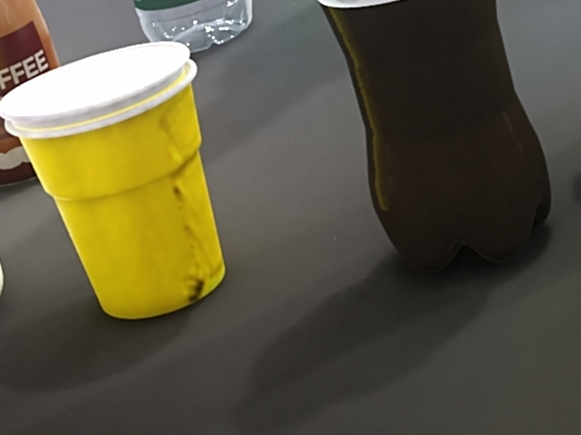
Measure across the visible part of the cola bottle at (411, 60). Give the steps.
Physical size ≈ 5.2 cm
Edges: (350, 77), (501, 37)
Size in pixels = √((501 - 350)² + (77 - 37)²) = 156 px
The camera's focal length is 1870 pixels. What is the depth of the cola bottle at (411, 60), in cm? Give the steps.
Depth = focal length · physical size / size in pixels = 1870 · 5.2 / 156 = 62.3 cm
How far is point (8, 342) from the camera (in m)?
0.716
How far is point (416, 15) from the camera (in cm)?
60.6
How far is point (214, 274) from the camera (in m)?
0.699
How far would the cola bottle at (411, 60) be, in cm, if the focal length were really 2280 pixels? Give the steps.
Depth = focal length · physical size / size in pixels = 2280 · 5.2 / 156 = 76.0 cm
